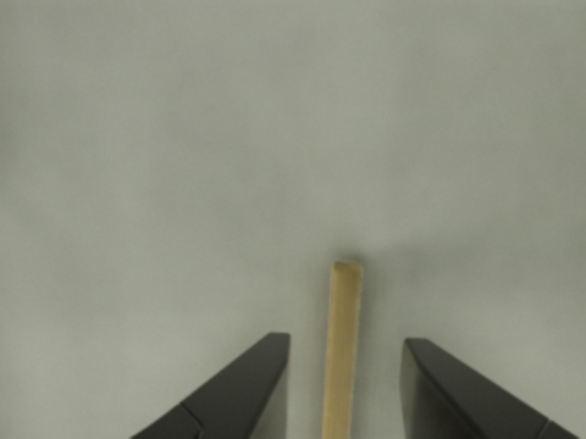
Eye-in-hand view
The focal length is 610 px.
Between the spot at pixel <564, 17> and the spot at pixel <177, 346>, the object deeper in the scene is the spot at pixel <177, 346>.
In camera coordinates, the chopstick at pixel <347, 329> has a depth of 11.9 cm.
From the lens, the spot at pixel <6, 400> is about 13.4 cm away.
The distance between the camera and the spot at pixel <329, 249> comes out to 12.0 cm.
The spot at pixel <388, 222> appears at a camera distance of 11.8 cm.
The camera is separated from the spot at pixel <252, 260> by 12.2 cm.
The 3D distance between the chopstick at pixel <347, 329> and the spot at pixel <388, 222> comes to 2.2 cm.
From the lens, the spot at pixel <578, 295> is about 12.1 cm away.
